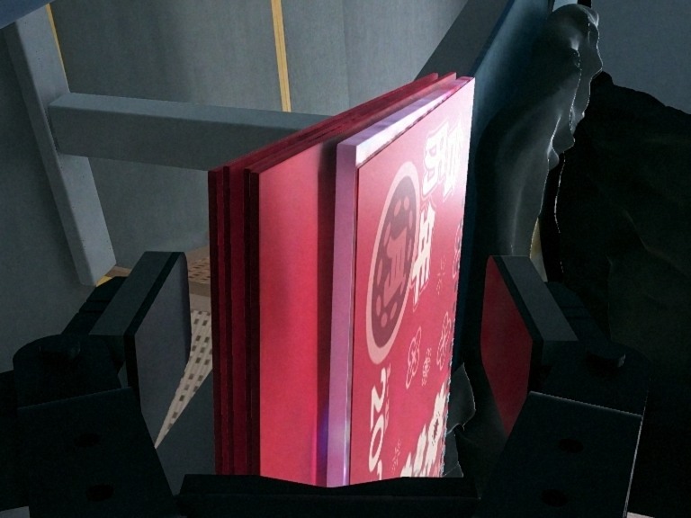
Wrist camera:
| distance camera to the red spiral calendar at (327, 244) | 18.0 cm. |
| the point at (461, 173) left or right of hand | Right. |
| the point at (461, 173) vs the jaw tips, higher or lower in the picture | Higher. |
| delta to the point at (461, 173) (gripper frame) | Right by 4.2 cm, then down by 1.4 cm, then forward by 14.2 cm. |
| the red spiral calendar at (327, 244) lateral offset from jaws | Left by 0.2 cm. |
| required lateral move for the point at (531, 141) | Right. |
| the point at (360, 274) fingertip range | 2.7 cm. |
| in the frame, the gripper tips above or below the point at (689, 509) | Above. |
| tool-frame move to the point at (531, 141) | Right by 8.7 cm, then down by 2.4 cm, then forward by 23.4 cm. |
